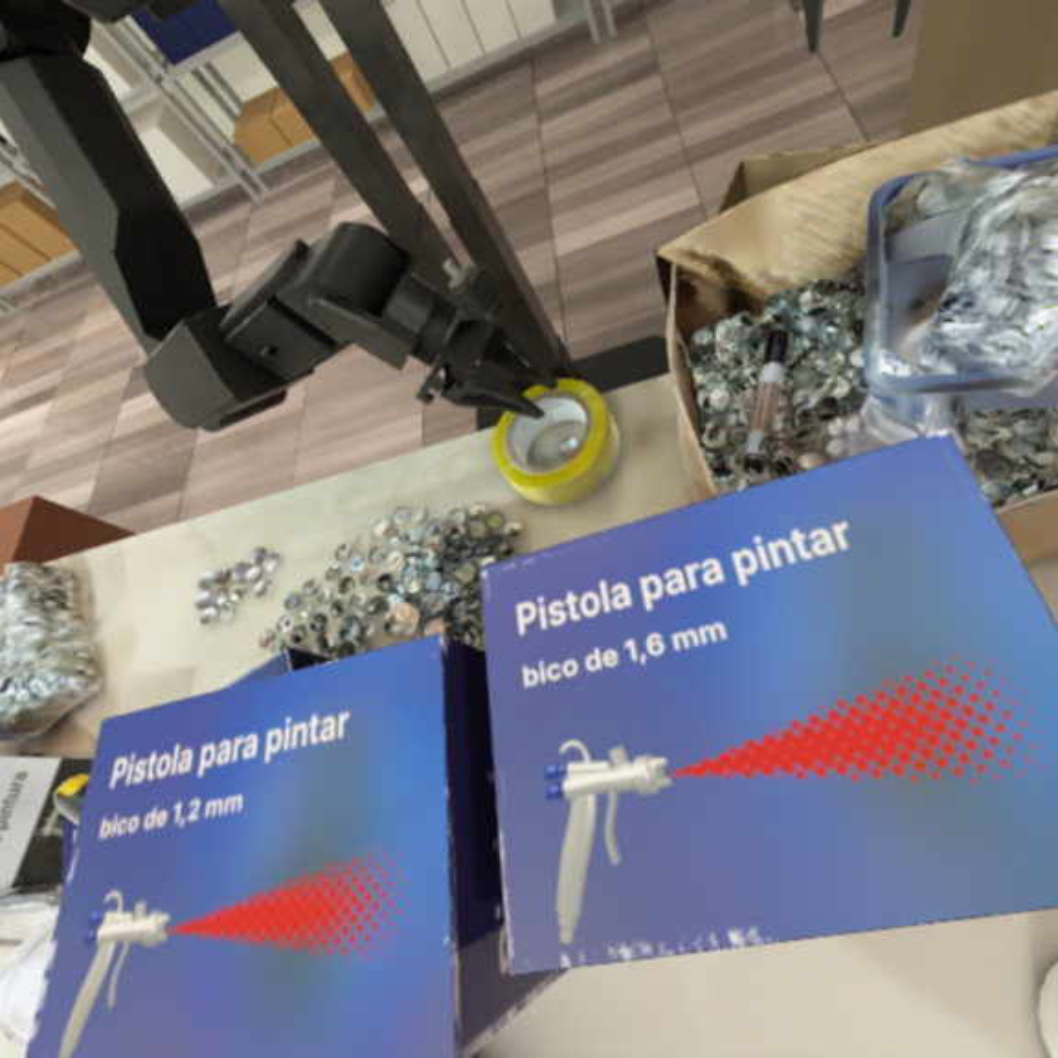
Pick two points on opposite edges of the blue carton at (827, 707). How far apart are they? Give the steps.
Real size ~ 12.9 cm
Endpoints: (798, 472), (856, 933)
Size in pixels = sqrt((856 - 798)**2 + (933 - 472)**2) = 465 px
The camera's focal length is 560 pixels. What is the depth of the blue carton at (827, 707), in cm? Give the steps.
Distance = focal length * real size / size in pixels = 560 * 12.9 / 465 = 15.5 cm
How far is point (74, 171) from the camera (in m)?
0.515
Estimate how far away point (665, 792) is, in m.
0.164
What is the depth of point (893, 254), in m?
0.397
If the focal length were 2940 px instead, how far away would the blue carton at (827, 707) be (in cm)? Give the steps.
Distance = focal length * real size / size in pixels = 2940 * 12.9 / 465 = 81.6 cm
